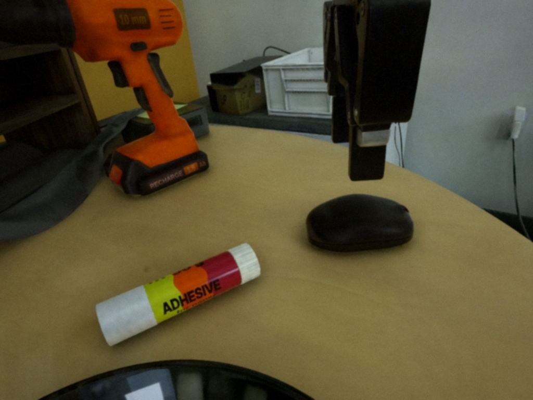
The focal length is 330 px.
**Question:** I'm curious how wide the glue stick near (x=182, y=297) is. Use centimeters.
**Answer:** around 2.8 cm

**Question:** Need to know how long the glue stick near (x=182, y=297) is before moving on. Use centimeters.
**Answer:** around 8.1 cm

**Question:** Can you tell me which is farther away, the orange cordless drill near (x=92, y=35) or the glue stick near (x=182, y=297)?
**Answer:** the orange cordless drill

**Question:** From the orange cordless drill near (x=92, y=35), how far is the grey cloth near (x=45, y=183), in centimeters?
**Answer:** around 24.1 cm

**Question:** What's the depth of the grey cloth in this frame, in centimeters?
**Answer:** around 46.9 cm

